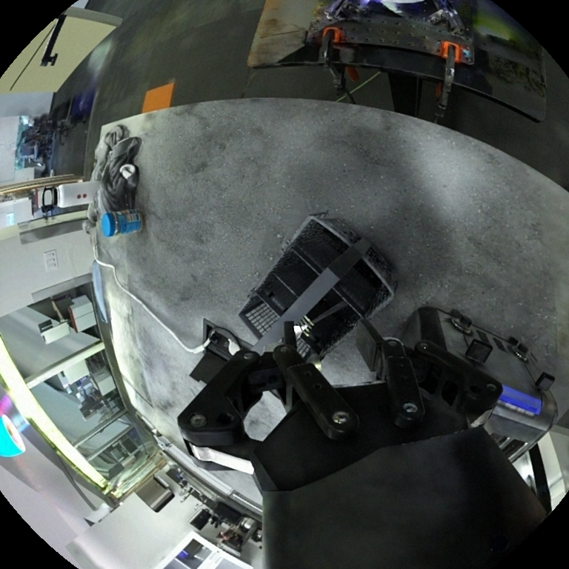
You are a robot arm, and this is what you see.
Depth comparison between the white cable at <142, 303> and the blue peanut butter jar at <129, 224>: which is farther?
The white cable.
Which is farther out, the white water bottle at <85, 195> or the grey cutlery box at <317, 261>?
The white water bottle.
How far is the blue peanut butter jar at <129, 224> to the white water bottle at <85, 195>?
Approximately 35.4 centimetres.
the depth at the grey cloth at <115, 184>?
Approximately 59.7 centimetres.
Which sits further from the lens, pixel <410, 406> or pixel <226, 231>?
Pixel <226, 231>.
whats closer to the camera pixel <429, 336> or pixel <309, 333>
Pixel <429, 336>.
